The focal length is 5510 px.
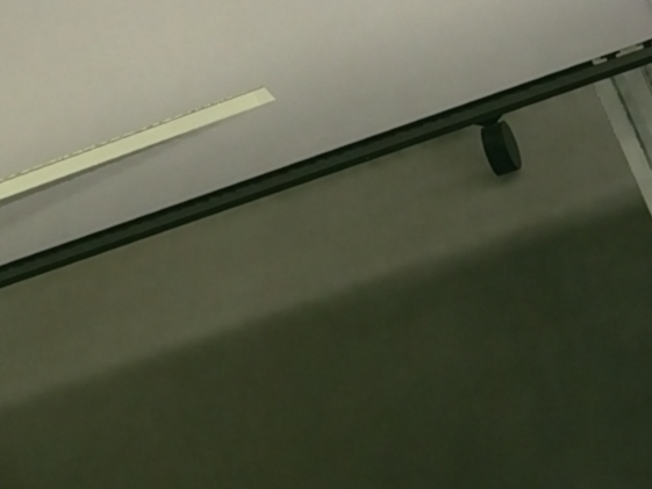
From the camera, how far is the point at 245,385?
5.72 metres

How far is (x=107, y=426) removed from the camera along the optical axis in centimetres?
577.1

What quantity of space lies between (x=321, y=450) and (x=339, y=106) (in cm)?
125.4

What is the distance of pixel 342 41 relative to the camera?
4264 millimetres

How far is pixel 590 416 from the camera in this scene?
5320mm

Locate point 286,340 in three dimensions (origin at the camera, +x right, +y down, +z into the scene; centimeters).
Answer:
(-4.1, 10.1, 577.5)

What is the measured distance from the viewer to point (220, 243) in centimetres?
608.2

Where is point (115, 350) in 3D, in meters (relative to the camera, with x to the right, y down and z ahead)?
(-0.227, 0.114, 5.941)

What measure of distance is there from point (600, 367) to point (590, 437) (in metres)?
0.14

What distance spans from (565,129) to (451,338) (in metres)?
0.44

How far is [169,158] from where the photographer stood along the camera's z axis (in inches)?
170.25

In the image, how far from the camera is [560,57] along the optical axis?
13.953 ft

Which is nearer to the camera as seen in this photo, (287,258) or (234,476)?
(234,476)

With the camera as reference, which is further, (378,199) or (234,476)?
(378,199)

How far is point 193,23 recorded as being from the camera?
168.08 inches

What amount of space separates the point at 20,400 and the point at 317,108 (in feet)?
5.54

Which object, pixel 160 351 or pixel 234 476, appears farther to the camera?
pixel 160 351

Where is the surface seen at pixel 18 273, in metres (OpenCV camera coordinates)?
(-0.244, 0.023, 4.367)

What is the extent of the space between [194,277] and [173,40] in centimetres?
176.2

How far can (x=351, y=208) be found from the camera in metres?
6.01

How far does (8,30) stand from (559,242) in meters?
1.51
